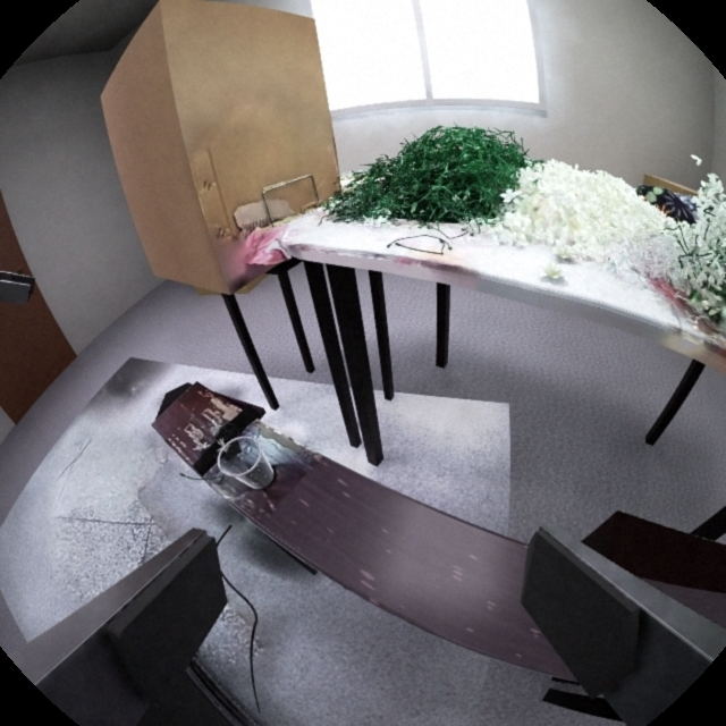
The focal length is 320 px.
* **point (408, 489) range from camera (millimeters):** 971
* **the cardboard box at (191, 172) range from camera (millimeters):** 361
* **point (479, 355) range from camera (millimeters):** 1423
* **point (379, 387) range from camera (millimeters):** 1354
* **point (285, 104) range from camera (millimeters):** 447
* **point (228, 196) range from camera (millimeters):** 431
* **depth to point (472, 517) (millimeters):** 857
